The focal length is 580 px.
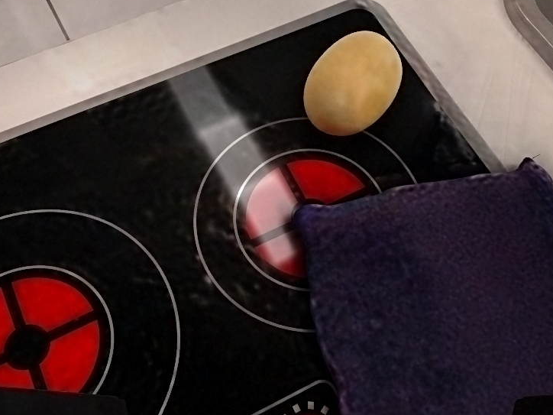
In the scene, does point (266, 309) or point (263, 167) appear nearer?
point (266, 309)

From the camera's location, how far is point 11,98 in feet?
0.819

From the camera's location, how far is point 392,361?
191mm

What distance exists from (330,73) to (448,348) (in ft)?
0.345

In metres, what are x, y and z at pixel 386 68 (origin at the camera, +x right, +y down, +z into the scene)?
(0.041, -0.051, 0.217)

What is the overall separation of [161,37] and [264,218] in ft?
0.338

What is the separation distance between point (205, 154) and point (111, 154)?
3.7cm

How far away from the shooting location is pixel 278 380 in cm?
19.5

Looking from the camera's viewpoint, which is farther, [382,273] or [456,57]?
[456,57]

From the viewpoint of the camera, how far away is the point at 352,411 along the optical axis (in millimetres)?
184

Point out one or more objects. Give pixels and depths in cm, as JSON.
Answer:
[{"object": "purple cloth", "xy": [412, 338], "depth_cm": 19.4}, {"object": "egg-shaped toy", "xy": [343, 70], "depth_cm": 21.2}]

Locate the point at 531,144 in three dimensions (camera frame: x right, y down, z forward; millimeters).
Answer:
(106, -26, 241)

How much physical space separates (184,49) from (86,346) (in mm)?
136

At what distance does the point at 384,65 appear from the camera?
0.217 meters

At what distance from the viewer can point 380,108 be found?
0.718ft

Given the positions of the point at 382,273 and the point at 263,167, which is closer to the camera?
the point at 382,273

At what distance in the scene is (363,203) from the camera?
0.217 m

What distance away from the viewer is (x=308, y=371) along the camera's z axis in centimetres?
19.6
